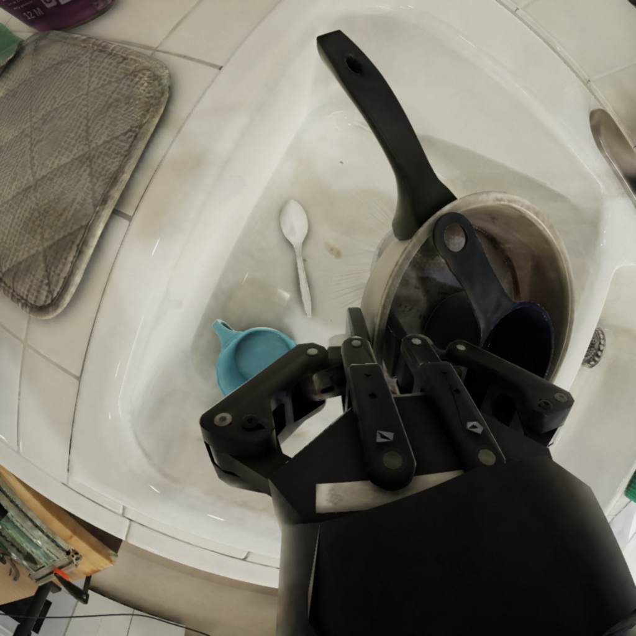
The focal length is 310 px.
Question for the scene: gripper goes 5 inches ahead in its facing direction — is the white plastic teaspoon at (291, 218) still beyond it? True or false?

true

Need to align with the white plastic teaspoon at (291, 218): what's my horizontal and vertical correction?

To face the white plastic teaspoon at (291, 218) head-on, the hand should translate 2.2 inches to the left and 1.3 inches up.

